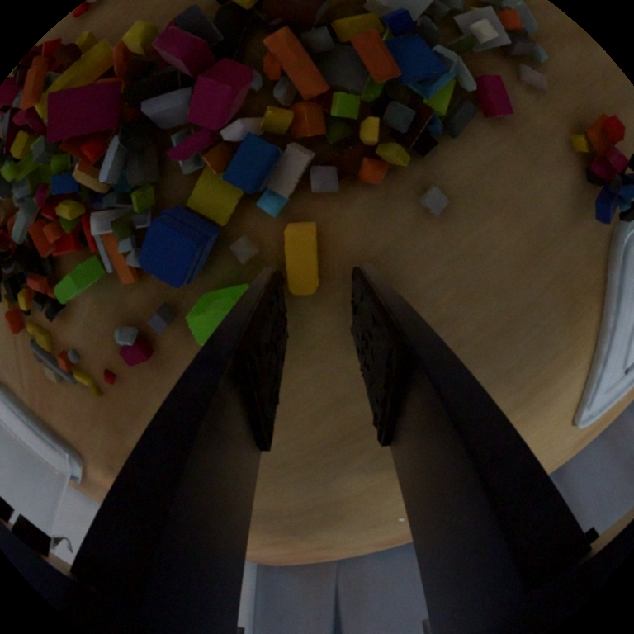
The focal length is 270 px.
The camera is separated from the blue brick located at <175, 253> by eight centimetres.
Of point <342, 348> and the yellow brick located at <305, 232>, the one nearer the lens is the yellow brick located at <305, 232>.
Point <34, 237> lies at roughly seven centimetres from the camera.
As the crow flies, the blue brick located at <175, 253> to the yellow brick located at <305, 232> is four centimetres.
The segment joining point <111, 296> and point <115, 257> has a length of three centimetres.
Measured from the camera, point <604, 345> sits behind point <82, 143> by six centimetres.
